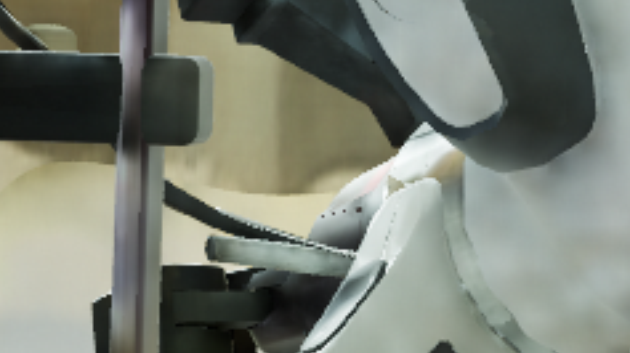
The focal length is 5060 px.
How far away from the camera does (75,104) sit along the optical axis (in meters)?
0.911

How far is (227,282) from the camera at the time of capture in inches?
58.23

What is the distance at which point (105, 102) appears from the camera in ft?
2.985

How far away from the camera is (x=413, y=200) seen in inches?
53.47

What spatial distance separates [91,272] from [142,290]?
1.419m

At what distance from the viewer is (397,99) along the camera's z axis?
1.398m

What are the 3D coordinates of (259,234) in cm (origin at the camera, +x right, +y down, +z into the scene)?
(-1.5, 1.6, 138.1)

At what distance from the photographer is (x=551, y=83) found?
1.270m

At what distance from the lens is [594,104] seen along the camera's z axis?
1.272 m

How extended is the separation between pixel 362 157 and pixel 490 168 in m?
0.823

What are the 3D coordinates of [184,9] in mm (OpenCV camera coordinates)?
(-36, -46, 1386)

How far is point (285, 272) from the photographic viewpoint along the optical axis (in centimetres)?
144.1

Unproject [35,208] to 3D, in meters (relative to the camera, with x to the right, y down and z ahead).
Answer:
(-0.129, 0.015, 2.332)

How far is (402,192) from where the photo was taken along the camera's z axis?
4.485 ft
